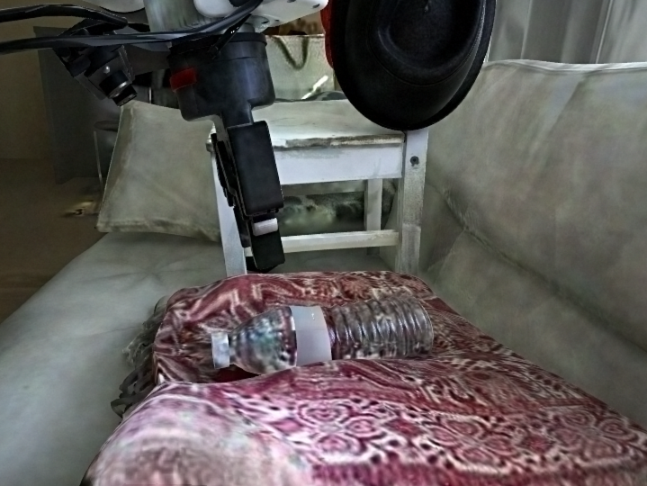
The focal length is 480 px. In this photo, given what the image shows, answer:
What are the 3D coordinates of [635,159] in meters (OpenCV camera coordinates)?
(0.275, -0.073, 0.425)

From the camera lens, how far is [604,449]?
295 mm

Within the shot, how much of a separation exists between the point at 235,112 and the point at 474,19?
0.311m

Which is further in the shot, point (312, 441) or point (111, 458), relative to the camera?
point (312, 441)

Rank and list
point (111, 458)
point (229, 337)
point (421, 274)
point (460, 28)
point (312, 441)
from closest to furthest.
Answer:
point (111, 458), point (312, 441), point (229, 337), point (460, 28), point (421, 274)

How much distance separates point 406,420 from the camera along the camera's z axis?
11.17 inches

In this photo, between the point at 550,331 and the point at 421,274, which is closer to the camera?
the point at 550,331

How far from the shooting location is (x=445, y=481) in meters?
0.258

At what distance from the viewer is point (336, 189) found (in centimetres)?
91.5

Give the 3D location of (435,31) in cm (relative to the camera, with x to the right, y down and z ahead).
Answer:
(12.3, -23.3, 52.4)

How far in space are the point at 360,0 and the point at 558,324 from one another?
408 mm

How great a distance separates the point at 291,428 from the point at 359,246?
46.5 cm

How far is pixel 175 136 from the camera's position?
99.6cm

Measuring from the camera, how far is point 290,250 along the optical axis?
0.698 m

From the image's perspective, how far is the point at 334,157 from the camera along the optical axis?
0.638 meters

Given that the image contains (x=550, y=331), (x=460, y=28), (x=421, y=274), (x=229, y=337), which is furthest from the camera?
(x=421, y=274)

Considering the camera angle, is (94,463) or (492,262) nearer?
(94,463)

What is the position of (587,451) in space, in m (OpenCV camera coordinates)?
(0.160, 0.127, 0.294)

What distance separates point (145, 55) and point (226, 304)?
273 mm

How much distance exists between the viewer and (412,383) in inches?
13.01

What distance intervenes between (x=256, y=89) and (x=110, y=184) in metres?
0.723

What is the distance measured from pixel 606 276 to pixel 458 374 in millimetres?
168

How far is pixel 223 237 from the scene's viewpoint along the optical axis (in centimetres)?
66.3
